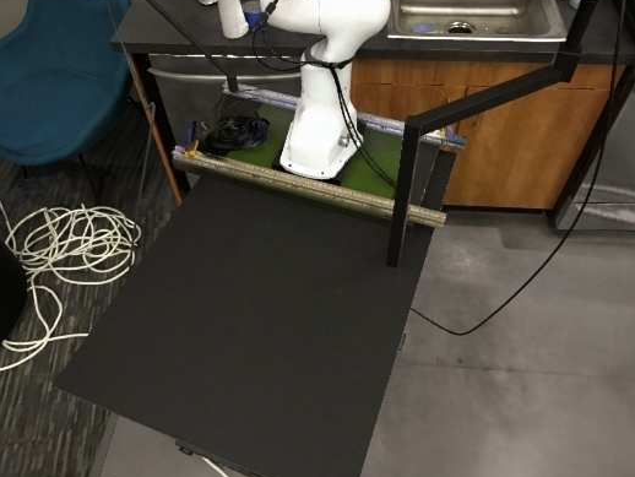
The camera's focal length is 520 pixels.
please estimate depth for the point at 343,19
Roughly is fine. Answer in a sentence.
The camera is separated from the point at 343,19 by 3ft.
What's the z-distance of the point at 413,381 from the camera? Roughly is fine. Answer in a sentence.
The camera sees the point at 413,381 at a depth of 6ft.
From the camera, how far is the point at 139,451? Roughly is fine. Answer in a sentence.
The camera is separated from the point at 139,451 by 6ft.
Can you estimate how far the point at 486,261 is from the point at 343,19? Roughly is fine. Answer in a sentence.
Measured point to point, the point at 343,19 and the point at 486,261 are 5ft apart.
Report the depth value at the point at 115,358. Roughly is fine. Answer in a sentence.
The point at 115,358 lies at roughly 3ft from the camera.
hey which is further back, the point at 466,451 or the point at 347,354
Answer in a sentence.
Of the point at 466,451 and the point at 347,354, the one sitting further away is the point at 466,451.
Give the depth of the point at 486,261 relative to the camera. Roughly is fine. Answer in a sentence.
The depth of the point at 486,261 is 7ft.
